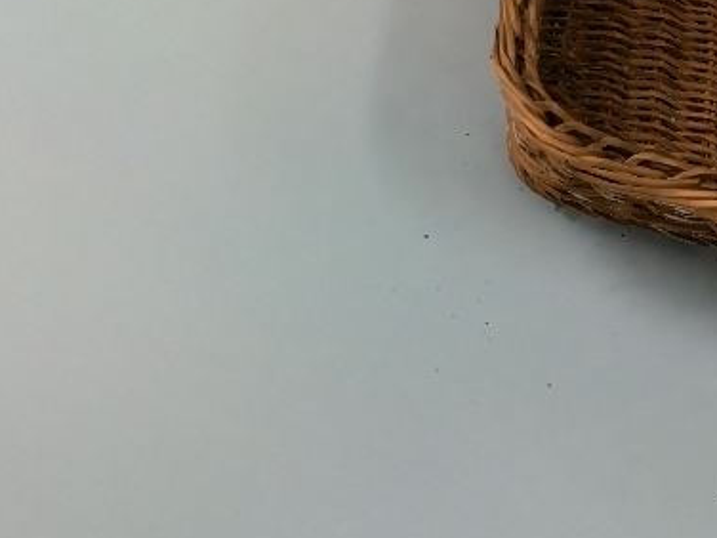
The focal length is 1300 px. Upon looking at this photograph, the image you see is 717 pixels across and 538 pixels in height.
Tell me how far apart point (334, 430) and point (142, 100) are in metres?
0.143

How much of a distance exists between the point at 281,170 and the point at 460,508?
0.140 metres

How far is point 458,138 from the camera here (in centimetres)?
50.6

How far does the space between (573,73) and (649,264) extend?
0.083 meters

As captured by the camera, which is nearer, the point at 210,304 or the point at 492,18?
the point at 210,304

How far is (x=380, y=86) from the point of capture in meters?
0.509

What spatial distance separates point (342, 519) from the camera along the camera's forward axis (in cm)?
41.5

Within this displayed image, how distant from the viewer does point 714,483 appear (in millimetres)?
456

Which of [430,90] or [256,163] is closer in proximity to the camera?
[256,163]

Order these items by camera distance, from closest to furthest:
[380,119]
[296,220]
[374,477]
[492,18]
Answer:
[374,477]
[296,220]
[380,119]
[492,18]

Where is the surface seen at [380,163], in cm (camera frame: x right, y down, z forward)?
(0.8, -4.0, 49.0)

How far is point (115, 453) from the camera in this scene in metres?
0.408

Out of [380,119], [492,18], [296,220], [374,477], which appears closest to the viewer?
[374,477]

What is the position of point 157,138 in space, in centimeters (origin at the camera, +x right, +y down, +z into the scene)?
(-7.3, -4.7, 47.1)

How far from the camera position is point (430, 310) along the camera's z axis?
463mm

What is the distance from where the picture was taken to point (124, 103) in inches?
18.69

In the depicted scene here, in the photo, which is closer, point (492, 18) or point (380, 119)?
point (380, 119)

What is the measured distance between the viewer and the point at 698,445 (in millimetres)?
463

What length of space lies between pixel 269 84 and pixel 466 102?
0.079m

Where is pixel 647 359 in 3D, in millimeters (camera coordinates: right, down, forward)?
(107, 33, 476)

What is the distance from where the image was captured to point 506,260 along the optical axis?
1.582 feet

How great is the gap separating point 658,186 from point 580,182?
0.045 metres

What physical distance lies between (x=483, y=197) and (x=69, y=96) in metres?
0.157
